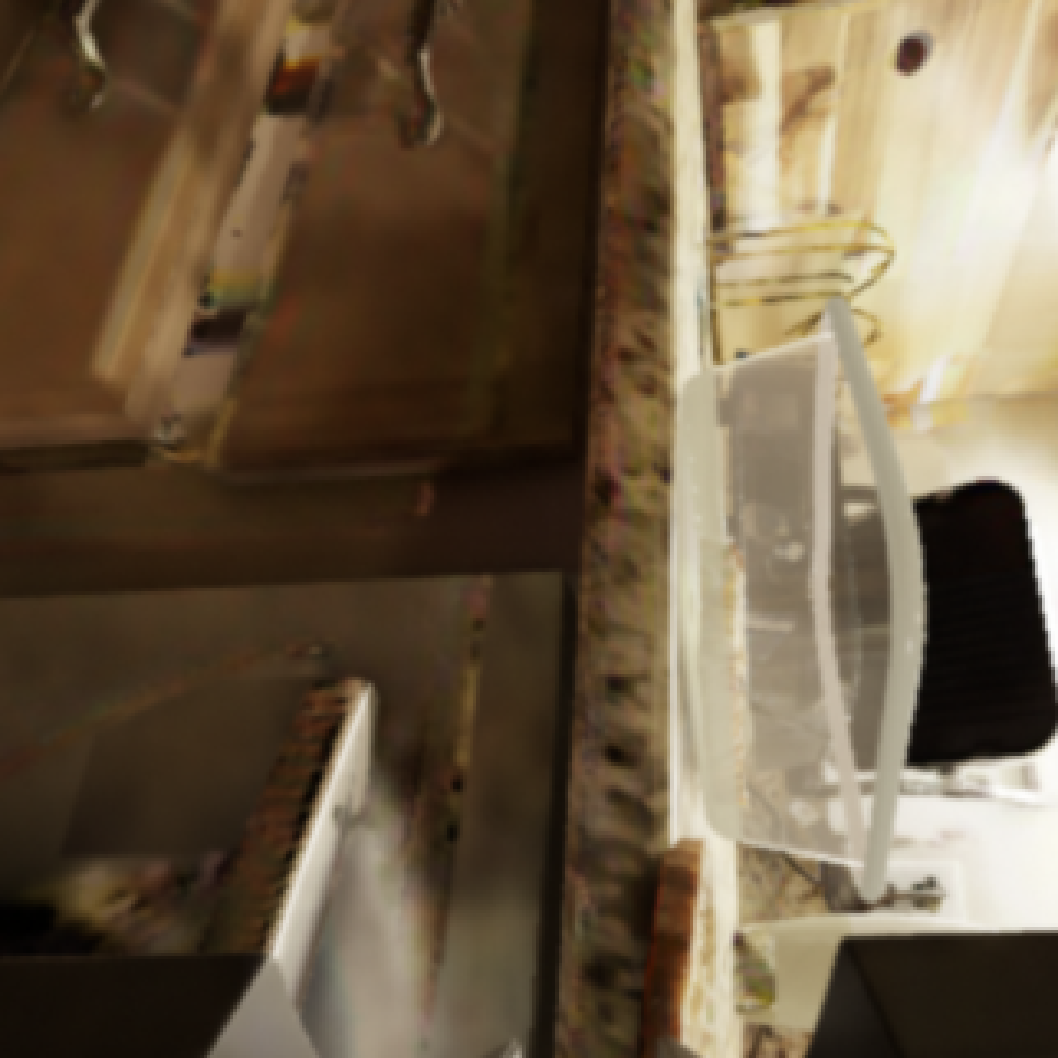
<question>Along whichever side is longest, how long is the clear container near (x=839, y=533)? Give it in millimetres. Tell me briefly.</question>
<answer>close to 171 mm</answer>
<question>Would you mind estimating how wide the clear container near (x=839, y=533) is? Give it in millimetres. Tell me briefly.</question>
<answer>61 mm, roughly.</answer>
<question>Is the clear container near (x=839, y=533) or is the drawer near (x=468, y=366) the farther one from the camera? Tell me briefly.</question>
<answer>The drawer is the more distant one.</answer>
